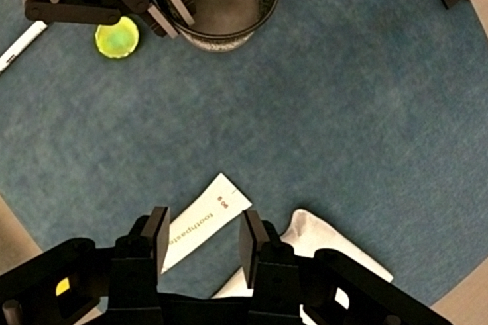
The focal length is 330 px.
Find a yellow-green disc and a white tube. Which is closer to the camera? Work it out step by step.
Yellow-green disc: pixel (124, 30), depth ≈ 34.3 cm
White tube: pixel (185, 239), depth ≈ 38.1 cm
Compare the depths: 34.3 < 38.1
Answer: yellow-green disc
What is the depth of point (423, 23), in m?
0.318
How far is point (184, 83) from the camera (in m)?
0.359
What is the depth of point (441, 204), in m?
0.380
